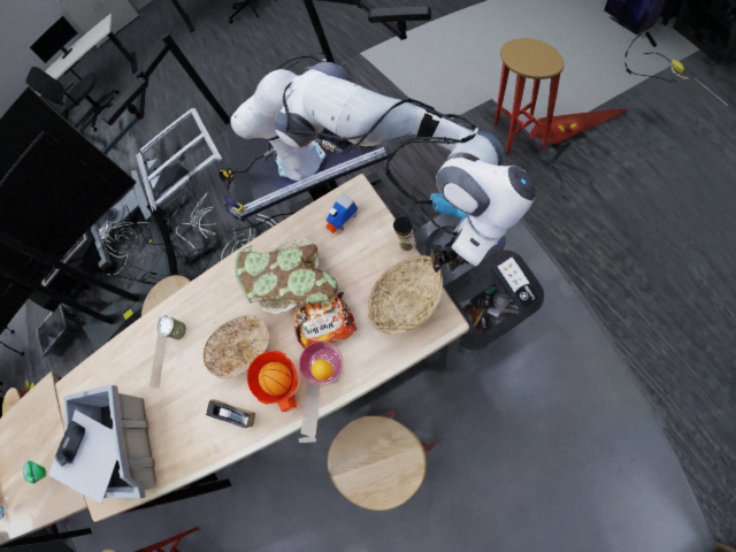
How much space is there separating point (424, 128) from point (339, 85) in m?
0.190

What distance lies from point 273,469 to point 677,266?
266.8 cm

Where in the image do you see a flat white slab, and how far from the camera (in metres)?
(89, 442), 0.932 metres

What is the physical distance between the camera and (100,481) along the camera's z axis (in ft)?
2.872

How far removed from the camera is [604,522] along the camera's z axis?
1.430 metres

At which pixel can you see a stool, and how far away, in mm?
[535,63], 1624 mm

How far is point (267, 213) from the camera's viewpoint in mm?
2452

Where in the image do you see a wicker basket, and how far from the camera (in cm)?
[408, 298], 102.4 cm

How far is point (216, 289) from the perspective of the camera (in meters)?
1.156

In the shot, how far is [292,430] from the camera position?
96.2cm

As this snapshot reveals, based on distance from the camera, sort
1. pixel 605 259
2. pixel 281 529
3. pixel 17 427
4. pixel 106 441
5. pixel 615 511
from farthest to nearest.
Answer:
1. pixel 605 259
2. pixel 281 529
3. pixel 615 511
4. pixel 17 427
5. pixel 106 441

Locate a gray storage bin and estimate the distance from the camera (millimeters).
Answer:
(137,476), 894 millimeters

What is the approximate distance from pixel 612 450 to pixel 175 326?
2079 millimetres

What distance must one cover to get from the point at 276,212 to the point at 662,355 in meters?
2.537

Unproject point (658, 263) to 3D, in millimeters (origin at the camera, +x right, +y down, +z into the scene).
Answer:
(1735, -72, 1815)

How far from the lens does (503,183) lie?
614 mm

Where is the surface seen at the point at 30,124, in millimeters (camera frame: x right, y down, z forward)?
(-1412, -633, 1057)

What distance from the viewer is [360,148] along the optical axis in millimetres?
1360

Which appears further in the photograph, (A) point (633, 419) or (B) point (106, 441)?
(A) point (633, 419)

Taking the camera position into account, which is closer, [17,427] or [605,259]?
[17,427]

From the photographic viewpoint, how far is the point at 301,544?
1.707 m
